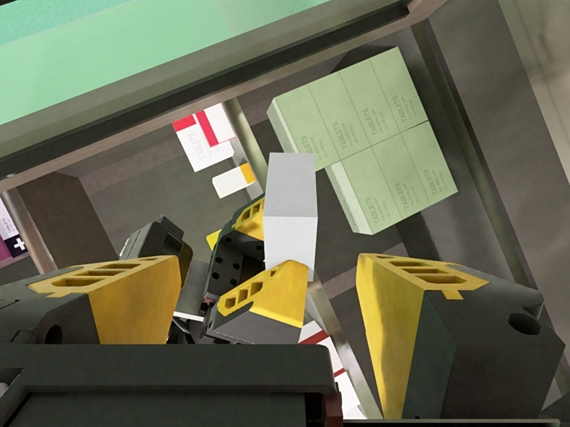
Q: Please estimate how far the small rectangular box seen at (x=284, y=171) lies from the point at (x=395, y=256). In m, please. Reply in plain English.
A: I get 0.121 meters.
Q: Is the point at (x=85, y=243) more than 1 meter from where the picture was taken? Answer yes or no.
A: No.
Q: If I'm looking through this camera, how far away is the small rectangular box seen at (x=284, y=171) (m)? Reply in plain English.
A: Close to 0.241 meters.
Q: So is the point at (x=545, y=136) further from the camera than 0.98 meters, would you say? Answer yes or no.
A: No.
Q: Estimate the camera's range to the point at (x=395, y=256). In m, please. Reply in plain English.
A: Looks like 0.134 meters.
